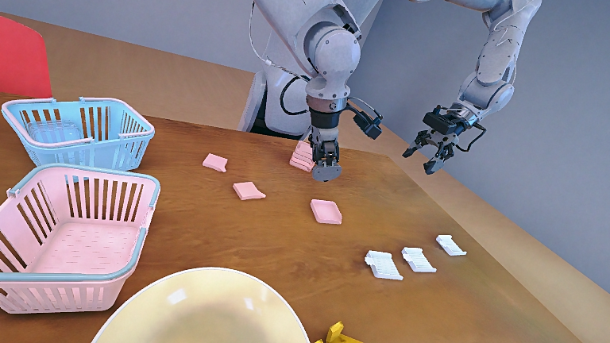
Give me the range from the camera to the white tray at (x=380, y=268). Round it. Answer: 0.50 m
In terms of distance from the camera, by what margin does the pink slab at (x=219, y=165) exceed pixel (x=114, y=232)? Round it. Answer: 0.20 m
What's the range from the camera to pixel (x=334, y=25)? Round it. Answer: 0.42 m
